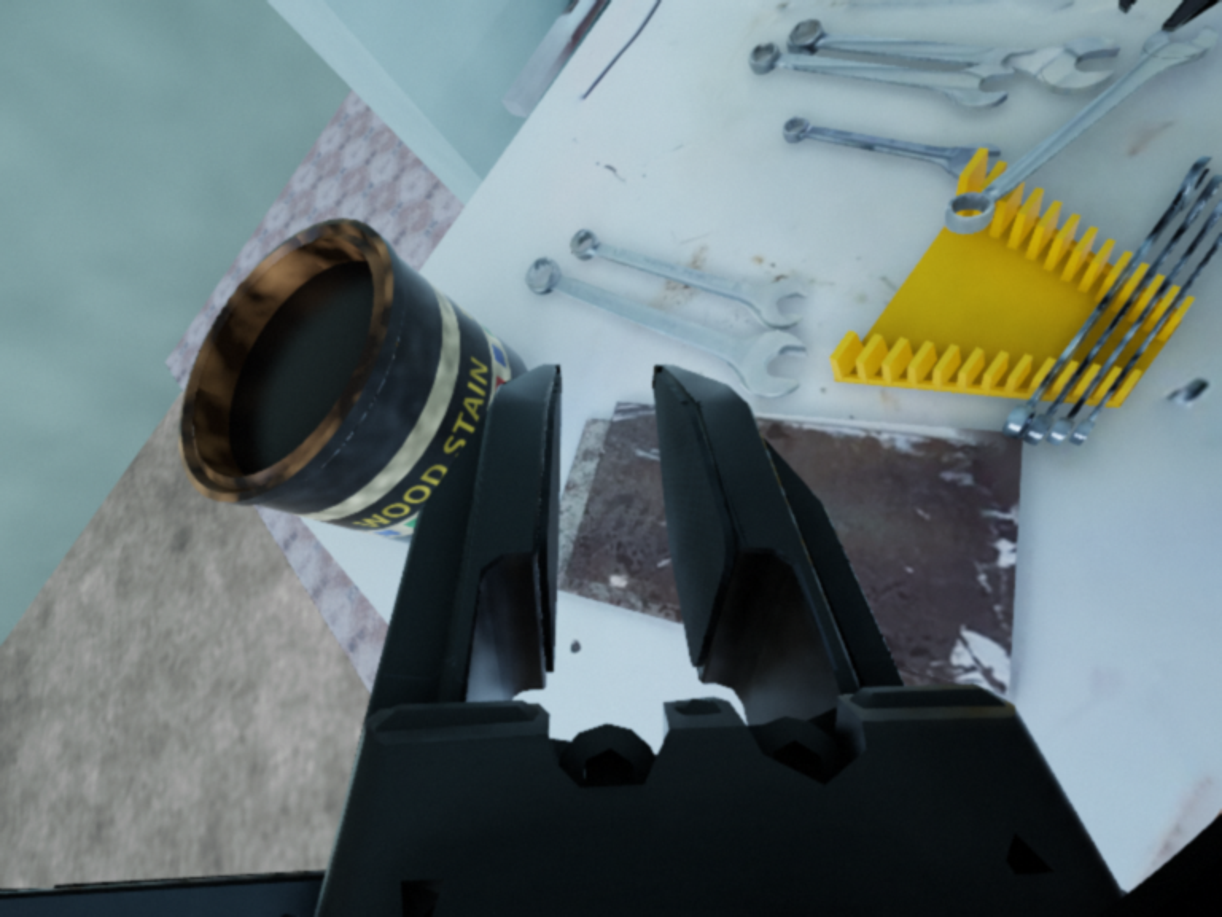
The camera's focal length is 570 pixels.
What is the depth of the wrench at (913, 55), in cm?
29.4
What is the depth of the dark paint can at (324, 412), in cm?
26.8
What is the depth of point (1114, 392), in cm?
22.3
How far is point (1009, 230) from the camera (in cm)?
26.0
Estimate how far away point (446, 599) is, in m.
0.06
